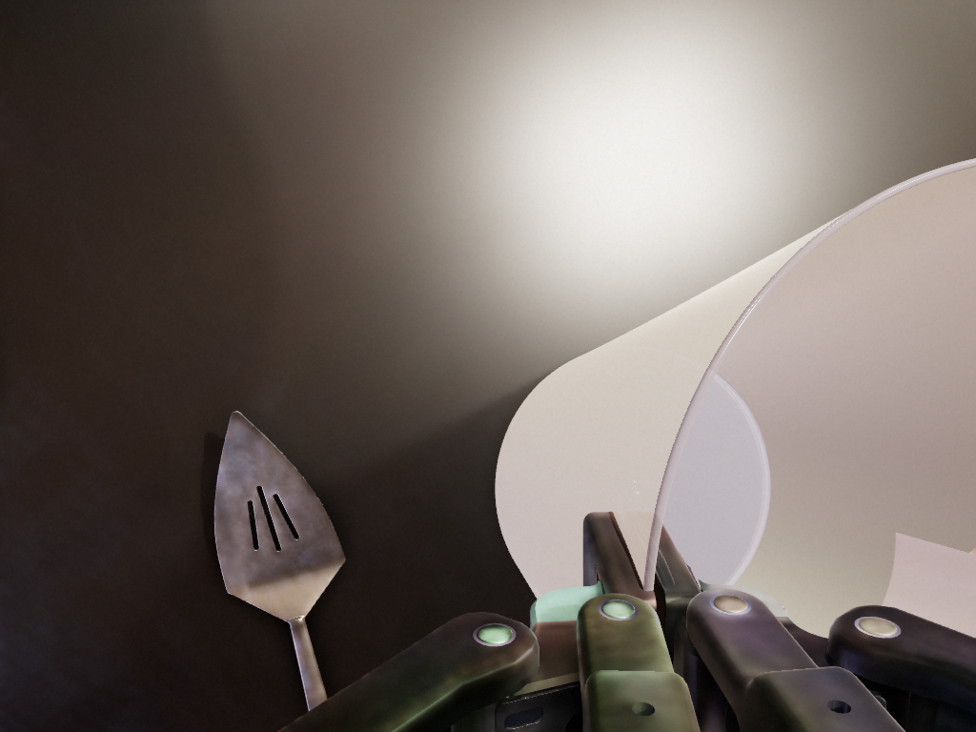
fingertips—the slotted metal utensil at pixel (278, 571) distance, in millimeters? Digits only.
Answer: 321
